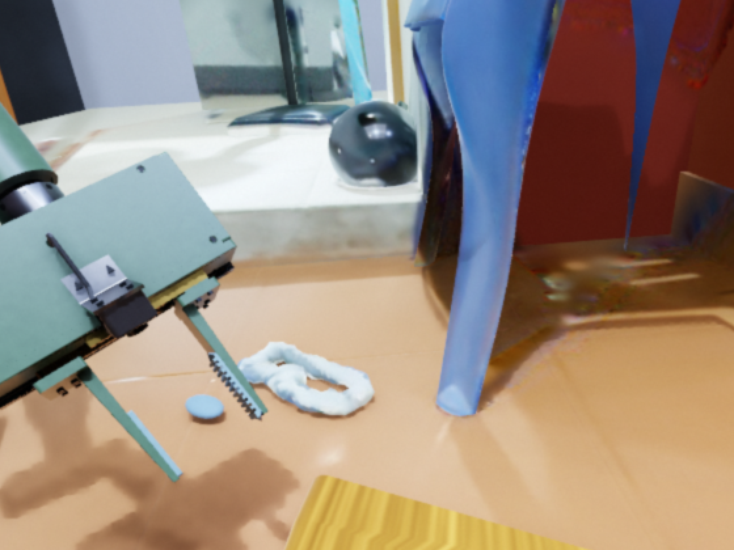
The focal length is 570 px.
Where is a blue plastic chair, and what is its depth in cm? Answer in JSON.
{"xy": [472, 58], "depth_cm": 44.6}
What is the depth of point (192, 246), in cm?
33.8
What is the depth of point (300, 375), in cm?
64.2
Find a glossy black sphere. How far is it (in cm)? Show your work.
Position in the image: (370, 136)
Endpoints: (369, 101), (375, 188)
Size in the image = sqrt((375 - 369)**2 + (188 - 101)**2) = 87 px
True size ~ 16.1 cm
Depth = focal length * true size / size in the image = 570 * 16.1 / 87 = 105.5 cm
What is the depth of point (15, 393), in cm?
31.1
